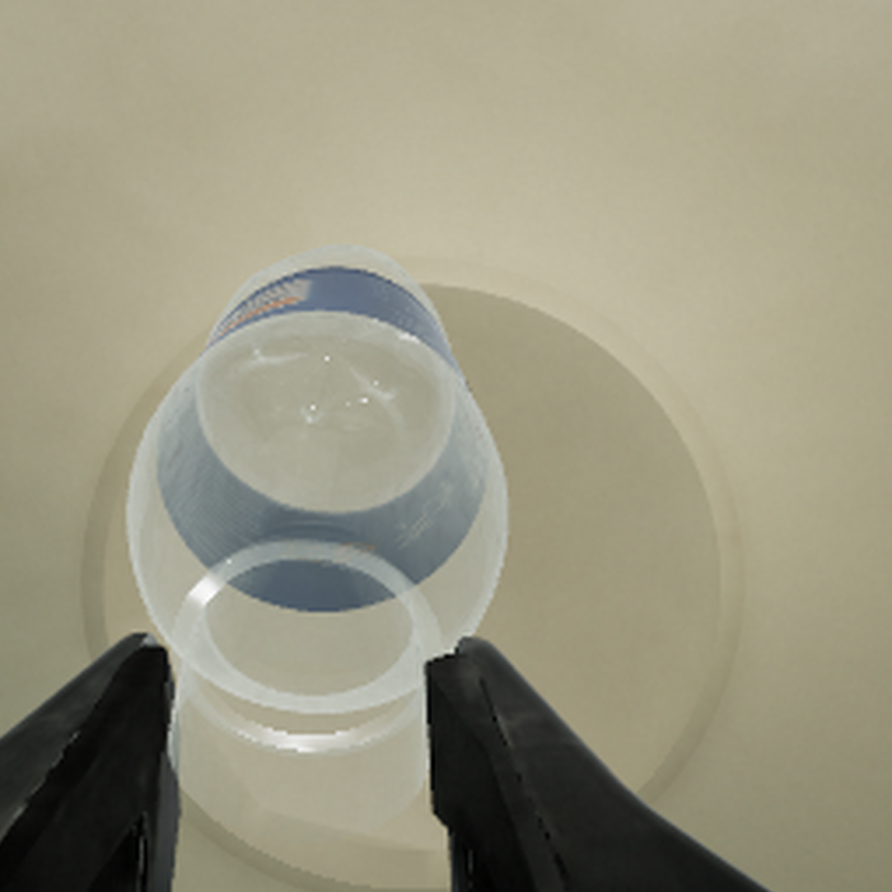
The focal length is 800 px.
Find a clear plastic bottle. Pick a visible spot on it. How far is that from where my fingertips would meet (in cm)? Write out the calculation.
Where the fingertips would meet: pixel (304, 688), depth ≈ 8.4 cm
Clear plastic bottle: pixel (351, 432), depth ≈ 9.7 cm
Ahead = object depth - fingertip depth = 9.7 - 8.4 = 1.3 cm
Right of the fingertips ≈ 0.5 cm
Down from the fingertips ≈ -2.8 cm
Total distance = √(ahead² + right² + down²) = √(1.3² + 0.5² + (-2.8)²) = 3.1 cm
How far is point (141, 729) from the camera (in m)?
0.063
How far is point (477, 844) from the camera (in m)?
0.056
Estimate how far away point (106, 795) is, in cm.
5.4
